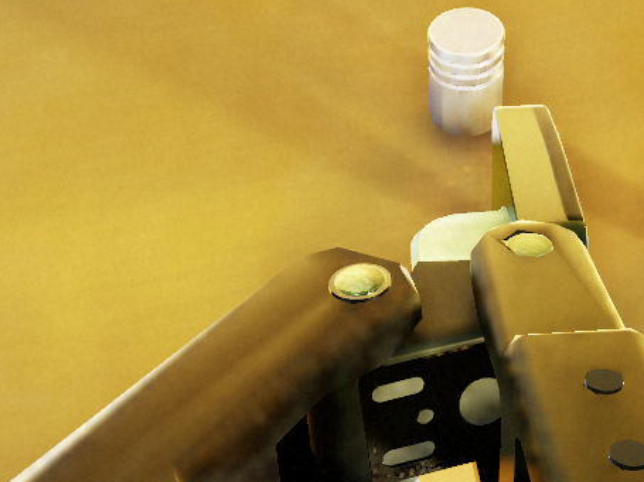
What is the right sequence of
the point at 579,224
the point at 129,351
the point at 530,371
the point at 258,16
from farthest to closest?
1. the point at 258,16
2. the point at 129,351
3. the point at 579,224
4. the point at 530,371

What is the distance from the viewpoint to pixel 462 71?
0.584ft

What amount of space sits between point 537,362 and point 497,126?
0.212 ft

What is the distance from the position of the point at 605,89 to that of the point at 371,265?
0.287ft

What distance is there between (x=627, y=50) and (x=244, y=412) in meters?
0.121

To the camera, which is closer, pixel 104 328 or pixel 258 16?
pixel 104 328

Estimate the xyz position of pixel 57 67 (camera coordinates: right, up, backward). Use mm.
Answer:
(-44, 29, -207)

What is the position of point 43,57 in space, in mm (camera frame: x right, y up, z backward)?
(-47, 31, -209)

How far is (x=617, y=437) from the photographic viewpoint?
87mm

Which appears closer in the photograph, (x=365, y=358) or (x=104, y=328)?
(x=365, y=358)

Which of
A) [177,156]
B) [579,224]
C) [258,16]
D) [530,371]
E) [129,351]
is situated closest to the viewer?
[530,371]

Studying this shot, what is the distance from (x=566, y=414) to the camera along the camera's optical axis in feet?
0.296

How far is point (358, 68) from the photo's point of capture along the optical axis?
20.1 cm

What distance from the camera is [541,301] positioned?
0.367 ft

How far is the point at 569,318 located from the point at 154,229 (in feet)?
0.280

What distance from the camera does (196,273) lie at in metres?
0.174

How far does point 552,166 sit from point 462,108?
4.2 centimetres

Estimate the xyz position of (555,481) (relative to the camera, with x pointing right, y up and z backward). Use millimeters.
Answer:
(16, -17, -85)

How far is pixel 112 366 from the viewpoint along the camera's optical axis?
16.4 centimetres

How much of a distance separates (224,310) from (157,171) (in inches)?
1.19

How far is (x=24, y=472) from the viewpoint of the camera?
9.5 centimetres

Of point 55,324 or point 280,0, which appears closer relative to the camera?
point 55,324

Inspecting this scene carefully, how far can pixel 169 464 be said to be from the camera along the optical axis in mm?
94
